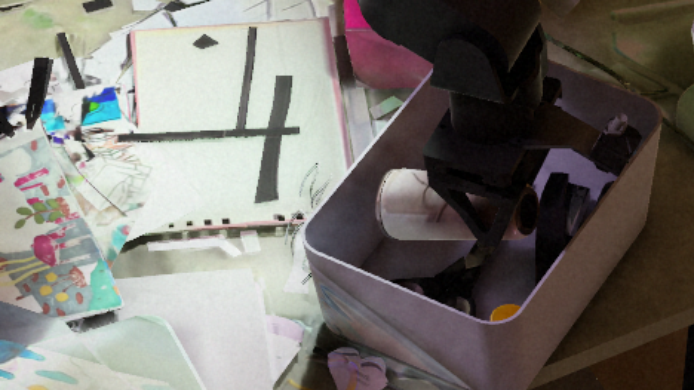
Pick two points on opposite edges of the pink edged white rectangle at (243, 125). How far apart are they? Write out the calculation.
Real size: about 15.7 cm
Edge pixels: (141, 133), (345, 118)
Apparent size = sqrt((345 - 141)^2 + (133 - 118)^2) = 205 px
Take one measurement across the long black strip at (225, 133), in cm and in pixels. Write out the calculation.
Real size: about 13.9 cm
Edge pixels: (117, 138), (299, 130)
Apparent size = sqrt((299 - 117)^2 + (138 - 130)^2) = 182 px
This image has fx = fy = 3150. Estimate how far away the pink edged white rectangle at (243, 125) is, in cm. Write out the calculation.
Depth = focal length * real size / apparent size = 3150 * 15.7 / 205 = 241.2 cm
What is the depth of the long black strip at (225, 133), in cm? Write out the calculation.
Depth = focal length * real size / apparent size = 3150 * 13.9 / 182 = 240.6 cm
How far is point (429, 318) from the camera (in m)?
2.186
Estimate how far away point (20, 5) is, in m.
2.515
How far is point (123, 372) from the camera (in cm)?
222.6
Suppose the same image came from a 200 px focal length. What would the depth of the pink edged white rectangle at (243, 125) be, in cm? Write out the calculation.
Depth = focal length * real size / apparent size = 200 * 15.7 / 205 = 15.3 cm
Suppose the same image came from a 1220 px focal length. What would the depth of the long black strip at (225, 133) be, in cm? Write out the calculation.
Depth = focal length * real size / apparent size = 1220 * 13.9 / 182 = 93.2 cm
